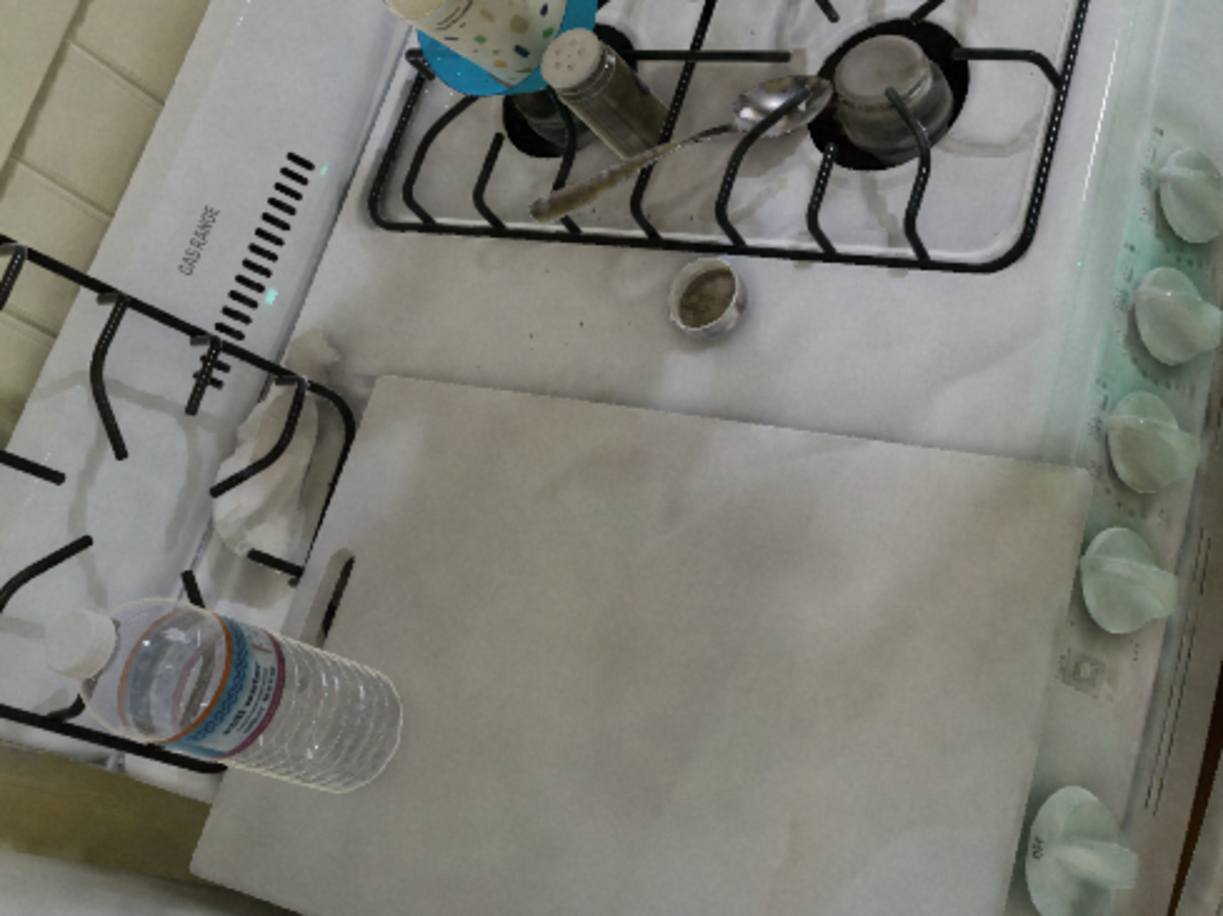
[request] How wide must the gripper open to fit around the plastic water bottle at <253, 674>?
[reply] 2.4 inches
